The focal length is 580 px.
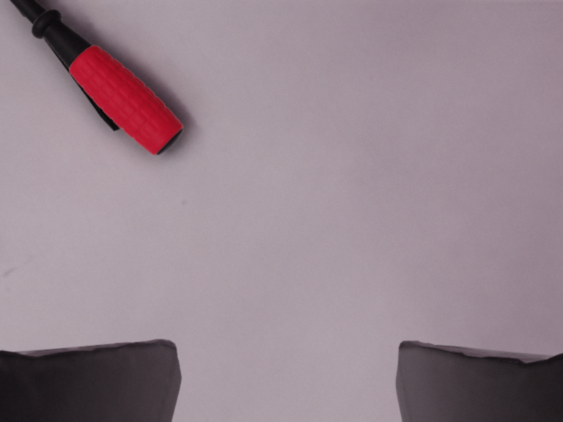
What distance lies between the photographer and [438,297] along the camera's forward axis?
1.062 ft

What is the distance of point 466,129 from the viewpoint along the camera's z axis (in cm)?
33.7

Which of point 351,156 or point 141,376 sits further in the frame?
point 351,156

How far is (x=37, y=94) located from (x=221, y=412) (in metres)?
0.180

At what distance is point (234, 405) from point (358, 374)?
68 mm

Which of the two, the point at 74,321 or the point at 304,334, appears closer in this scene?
the point at 74,321

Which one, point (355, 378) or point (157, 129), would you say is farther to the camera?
point (355, 378)

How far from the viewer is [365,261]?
0.316 meters

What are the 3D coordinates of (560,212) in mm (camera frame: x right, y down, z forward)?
(171, 1, 347)

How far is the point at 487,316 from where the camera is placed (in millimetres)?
330

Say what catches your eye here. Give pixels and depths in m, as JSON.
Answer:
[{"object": "red ribbed handle", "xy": [122, 86], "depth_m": 0.271}]

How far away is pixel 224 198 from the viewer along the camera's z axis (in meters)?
0.302

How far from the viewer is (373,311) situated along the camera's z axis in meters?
0.314

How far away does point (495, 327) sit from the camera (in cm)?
33.0

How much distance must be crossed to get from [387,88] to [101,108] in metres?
0.155

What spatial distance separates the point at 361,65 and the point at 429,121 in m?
0.051

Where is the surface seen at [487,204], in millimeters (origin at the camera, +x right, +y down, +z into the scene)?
(121, -4, 336)

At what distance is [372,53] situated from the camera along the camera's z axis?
328 mm
